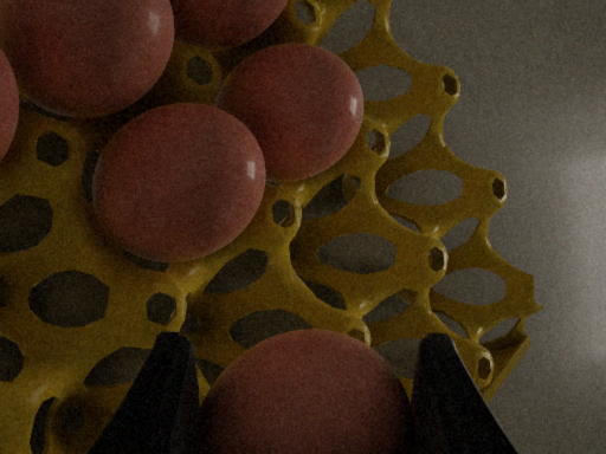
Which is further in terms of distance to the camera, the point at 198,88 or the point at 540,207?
the point at 540,207

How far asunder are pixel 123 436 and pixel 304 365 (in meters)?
0.031

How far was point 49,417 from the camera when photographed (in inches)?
7.97

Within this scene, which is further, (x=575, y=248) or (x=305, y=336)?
(x=575, y=248)

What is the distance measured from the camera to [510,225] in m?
0.366

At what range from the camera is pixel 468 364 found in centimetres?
26.2

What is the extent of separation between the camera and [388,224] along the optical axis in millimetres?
257

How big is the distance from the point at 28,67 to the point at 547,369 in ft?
0.988

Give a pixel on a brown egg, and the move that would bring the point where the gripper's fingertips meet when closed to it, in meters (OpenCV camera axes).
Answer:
(181,157), offset (-0.030, -0.043, 0.039)

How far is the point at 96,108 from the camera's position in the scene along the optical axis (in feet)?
0.591

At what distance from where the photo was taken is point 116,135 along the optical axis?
0.188m

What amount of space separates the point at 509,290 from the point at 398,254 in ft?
0.226

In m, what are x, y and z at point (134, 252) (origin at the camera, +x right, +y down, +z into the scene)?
(-0.046, 0.007, 0.194)

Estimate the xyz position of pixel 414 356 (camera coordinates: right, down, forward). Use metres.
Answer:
(0.049, 0.057, 0.312)

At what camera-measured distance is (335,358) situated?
119 millimetres

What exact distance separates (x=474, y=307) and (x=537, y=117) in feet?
0.483

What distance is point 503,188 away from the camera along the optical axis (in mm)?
285

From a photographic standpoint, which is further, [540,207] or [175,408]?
[540,207]
